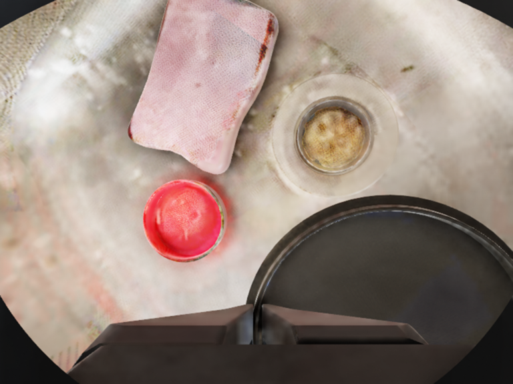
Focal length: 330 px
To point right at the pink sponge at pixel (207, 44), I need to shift 3.1 centimetres left and 13.1 centimetres up.
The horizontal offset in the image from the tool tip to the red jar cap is 4.7 centimetres left.
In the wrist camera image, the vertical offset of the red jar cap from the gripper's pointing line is 2.3 centimetres up.
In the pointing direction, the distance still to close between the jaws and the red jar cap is 11.2 centimetres.
